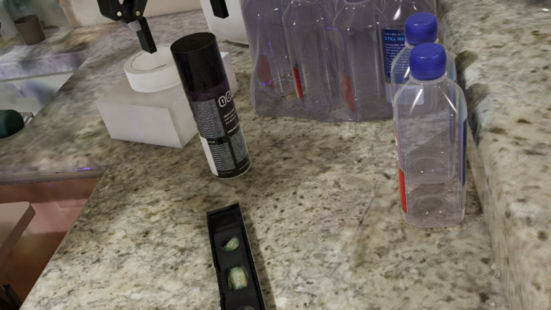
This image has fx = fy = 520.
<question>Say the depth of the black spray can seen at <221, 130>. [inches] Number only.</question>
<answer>23.6</answer>
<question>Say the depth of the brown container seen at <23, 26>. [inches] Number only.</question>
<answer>46.7</answer>
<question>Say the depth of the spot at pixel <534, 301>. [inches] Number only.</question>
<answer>12.0</answer>
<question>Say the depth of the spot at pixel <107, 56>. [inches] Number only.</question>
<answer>41.8</answer>
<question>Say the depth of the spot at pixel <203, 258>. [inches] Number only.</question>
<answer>21.2</answer>
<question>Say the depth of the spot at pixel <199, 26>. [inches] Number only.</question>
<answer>43.2</answer>
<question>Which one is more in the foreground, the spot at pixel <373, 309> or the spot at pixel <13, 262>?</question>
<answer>spot at pixel <373, 309></answer>
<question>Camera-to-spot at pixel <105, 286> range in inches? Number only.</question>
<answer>21.0</answer>
